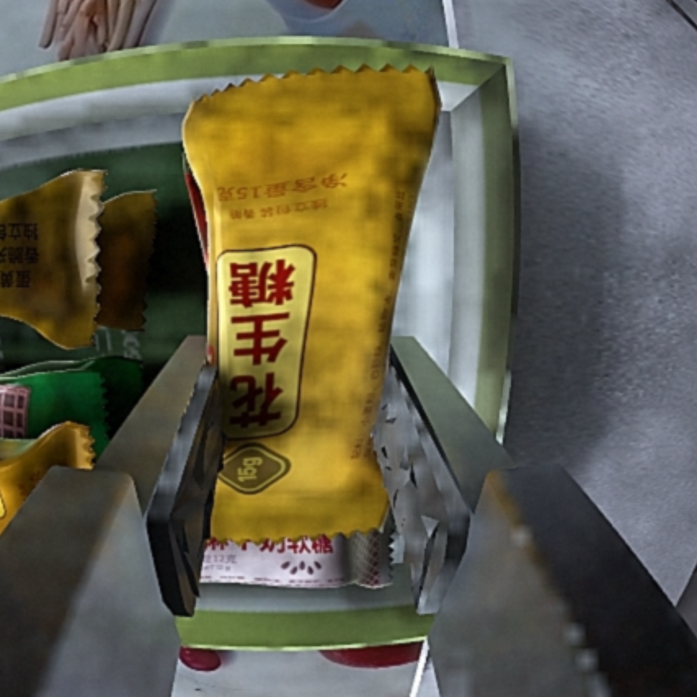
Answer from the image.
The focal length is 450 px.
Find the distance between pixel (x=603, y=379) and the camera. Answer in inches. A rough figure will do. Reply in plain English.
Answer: The estimated depth of pixel (x=603, y=379) from the camera is 5in.
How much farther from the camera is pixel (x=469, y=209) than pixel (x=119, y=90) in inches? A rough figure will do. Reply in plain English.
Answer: Subtracting the depth of pixel (x=119, y=90) from that of pixel (x=469, y=209) gives 1in.
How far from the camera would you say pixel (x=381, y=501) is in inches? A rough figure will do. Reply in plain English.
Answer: Seen from the camera, pixel (x=381, y=501) lies at a depth of 3in.
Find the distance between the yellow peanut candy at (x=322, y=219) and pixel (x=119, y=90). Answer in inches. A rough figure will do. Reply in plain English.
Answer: As the crow flies, the yellow peanut candy at (x=322, y=219) to pixel (x=119, y=90) is 3in.
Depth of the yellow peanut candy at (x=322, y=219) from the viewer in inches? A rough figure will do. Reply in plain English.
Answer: The yellow peanut candy at (x=322, y=219) appears at a camera distance of 2in.
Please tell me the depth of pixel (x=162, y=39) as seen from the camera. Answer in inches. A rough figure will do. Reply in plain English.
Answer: In camera coordinates, pixel (x=162, y=39) has a depth of 4in.
